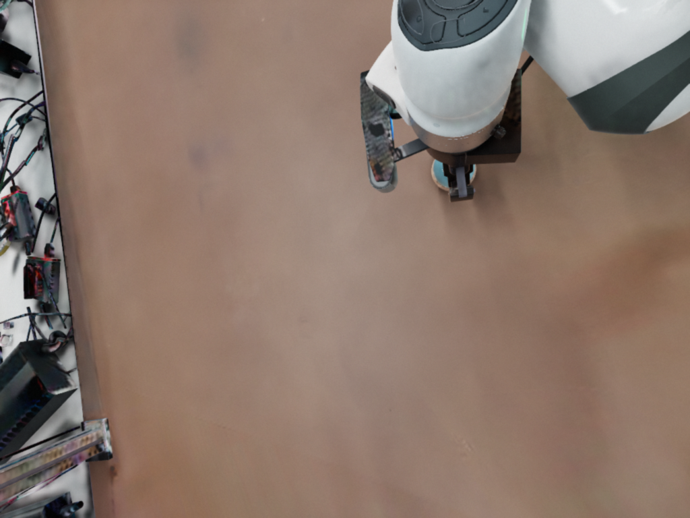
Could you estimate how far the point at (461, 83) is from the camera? 26.1 centimeters.
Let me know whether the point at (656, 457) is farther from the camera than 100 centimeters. No.
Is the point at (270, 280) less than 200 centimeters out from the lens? Yes.
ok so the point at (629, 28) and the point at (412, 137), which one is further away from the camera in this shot The point at (412, 137).
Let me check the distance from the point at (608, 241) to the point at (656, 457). 29.3 centimeters.
